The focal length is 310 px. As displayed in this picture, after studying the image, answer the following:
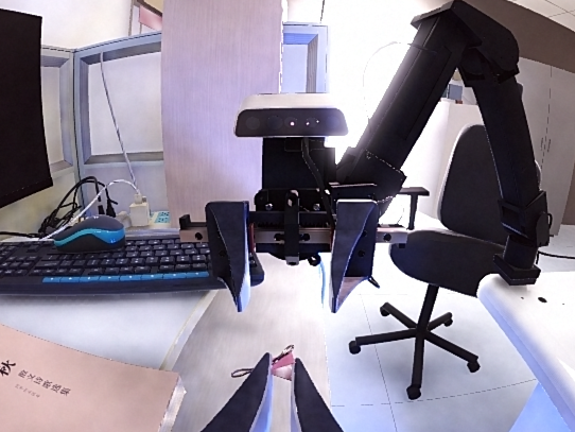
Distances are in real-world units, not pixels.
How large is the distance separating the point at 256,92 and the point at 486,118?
1.168 ft

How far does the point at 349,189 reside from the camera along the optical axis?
294 millimetres

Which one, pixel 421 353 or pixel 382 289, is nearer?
pixel 421 353

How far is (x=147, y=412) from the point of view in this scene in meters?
0.155

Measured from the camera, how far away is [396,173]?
12.05 inches

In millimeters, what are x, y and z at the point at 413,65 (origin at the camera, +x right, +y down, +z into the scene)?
(130, -160, 280)

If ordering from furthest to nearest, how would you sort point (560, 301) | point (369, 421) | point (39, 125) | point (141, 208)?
1. point (369, 421)
2. point (141, 208)
3. point (39, 125)
4. point (560, 301)

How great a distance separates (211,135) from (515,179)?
1.585 feet

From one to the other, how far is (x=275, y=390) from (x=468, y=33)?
429mm

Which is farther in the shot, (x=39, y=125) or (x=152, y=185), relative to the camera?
(x=152, y=185)

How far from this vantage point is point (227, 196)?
545mm

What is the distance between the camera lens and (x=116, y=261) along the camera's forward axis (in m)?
0.334

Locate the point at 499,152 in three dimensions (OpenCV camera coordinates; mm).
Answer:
(294, -92, 356)

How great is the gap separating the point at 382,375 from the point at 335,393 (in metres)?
0.229

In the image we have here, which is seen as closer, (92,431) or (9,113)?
(92,431)

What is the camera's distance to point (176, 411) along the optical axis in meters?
0.176

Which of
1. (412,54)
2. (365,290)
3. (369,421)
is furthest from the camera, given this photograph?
(365,290)

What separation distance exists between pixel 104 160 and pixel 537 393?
1.071 metres

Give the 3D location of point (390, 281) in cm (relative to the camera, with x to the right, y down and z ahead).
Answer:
(66.6, 42.1, 188.5)

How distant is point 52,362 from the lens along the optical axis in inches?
6.91

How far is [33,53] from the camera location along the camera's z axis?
0.359m

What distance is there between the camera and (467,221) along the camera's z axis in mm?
889

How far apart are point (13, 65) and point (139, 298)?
1.450 ft
